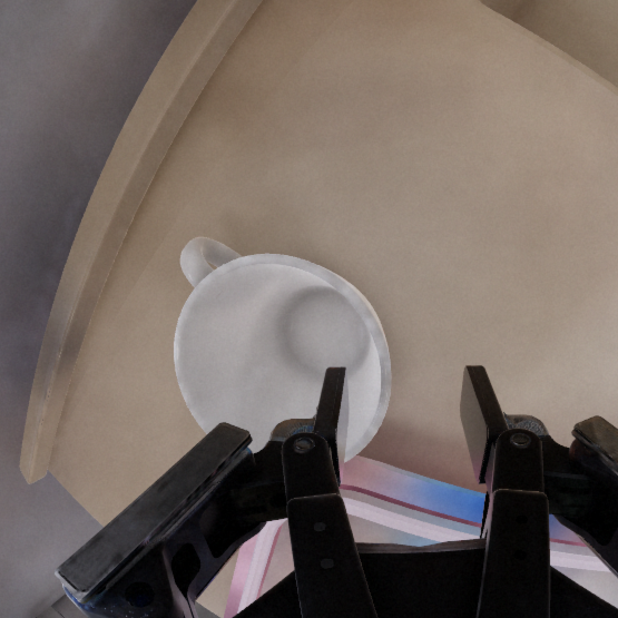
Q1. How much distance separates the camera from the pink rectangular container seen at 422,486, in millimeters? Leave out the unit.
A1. 202

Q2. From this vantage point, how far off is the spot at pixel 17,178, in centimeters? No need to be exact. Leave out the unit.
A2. 20

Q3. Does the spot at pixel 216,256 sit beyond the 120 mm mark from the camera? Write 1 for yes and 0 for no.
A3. 1

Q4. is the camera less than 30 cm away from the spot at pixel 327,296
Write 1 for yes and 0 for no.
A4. 1

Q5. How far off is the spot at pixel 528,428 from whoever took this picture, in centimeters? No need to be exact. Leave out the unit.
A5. 11

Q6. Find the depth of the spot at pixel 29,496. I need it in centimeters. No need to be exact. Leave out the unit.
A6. 38

